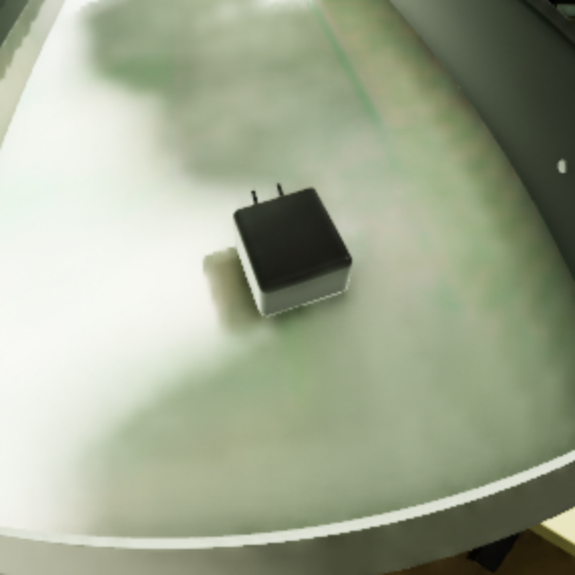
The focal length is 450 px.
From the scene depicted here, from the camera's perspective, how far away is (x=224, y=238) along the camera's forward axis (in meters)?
0.21

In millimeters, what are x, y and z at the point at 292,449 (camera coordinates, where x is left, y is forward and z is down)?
(-3, 166, 62)

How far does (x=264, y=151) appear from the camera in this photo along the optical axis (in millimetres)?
240

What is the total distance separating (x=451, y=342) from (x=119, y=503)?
0.15 m

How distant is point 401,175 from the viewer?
226 mm

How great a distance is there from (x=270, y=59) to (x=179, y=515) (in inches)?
10.97

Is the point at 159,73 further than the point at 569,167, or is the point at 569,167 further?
the point at 159,73

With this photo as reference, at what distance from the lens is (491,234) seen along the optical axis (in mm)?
205

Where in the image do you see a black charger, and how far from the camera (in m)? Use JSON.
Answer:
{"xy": [270, 248], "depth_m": 0.179}

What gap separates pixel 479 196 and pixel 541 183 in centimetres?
3.4

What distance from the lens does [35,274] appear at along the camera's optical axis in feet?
0.68

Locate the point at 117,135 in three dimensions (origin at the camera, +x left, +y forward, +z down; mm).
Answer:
(106, 256, -94)

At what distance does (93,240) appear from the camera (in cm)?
21.7

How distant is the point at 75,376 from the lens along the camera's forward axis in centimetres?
18.2

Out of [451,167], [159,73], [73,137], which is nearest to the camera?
[451,167]

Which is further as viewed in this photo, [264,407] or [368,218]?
[368,218]

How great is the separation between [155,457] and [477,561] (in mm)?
975

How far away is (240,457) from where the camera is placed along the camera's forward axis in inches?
6.49
